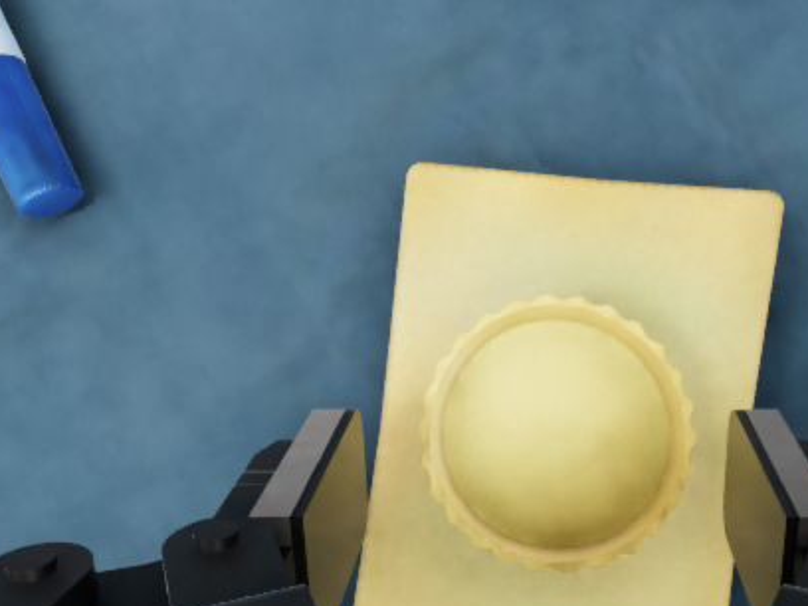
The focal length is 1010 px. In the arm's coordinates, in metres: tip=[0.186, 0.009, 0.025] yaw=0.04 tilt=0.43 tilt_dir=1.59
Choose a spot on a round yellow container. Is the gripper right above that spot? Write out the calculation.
Round yellow container: at (541, 424)
Going straight down, the gripper lands at: (545, 468)
Gap right in the picture ~ -0.001 m
Gap up in the picture ~ 0.008 m
Picture right, in the arm's axes = (cos(yaw), sin(yaw)) = (cos(0.04), sin(0.04)) = (0.999, 0.040)
Picture up, in the arm's axes = (-sin(yaw), cos(yaw)) = (-0.040, 0.999)
Move = gap right * picture right + gap up * picture up = -0.001 * (0.999, 0.040) + 0.008 * (-0.040, 0.999) = (-0.001, 0.008) m
Target = tip + move = (0.186, 0.009) + (-0.001, 0.008) = (0.185, 0.017) m
Length of the move = sqrt((-0.001)**2 + 0.008**2) = 0.008 m
Lined up (within 0.02 m)? 0.008 < 0.02, so yes
